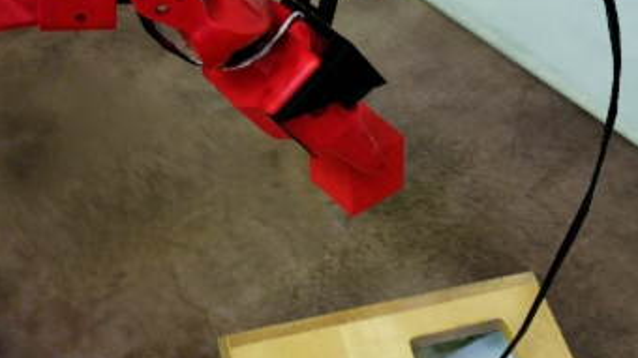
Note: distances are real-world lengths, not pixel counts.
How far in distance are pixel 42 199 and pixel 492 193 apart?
301 millimetres

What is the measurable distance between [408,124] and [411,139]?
15 mm

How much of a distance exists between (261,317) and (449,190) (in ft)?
0.510

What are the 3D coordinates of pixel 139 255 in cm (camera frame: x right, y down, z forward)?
(-11.3, 4.9, 58.6)

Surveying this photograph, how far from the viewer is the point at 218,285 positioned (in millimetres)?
566

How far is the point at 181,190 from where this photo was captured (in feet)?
2.042

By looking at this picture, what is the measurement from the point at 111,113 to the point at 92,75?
47 millimetres

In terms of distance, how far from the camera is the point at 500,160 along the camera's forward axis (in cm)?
62.7

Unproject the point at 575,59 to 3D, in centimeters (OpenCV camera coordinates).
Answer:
(18.9, -8.9, 67.4)

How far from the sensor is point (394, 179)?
491 millimetres

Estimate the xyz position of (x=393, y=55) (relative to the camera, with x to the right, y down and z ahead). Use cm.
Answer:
(5.7, -9.5, 70.8)

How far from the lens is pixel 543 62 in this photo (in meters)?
0.706

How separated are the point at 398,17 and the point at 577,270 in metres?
0.275

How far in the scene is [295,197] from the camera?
613 millimetres

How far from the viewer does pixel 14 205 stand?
24.43 inches

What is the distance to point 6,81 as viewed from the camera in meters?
0.708

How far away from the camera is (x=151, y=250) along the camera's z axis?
0.588 meters
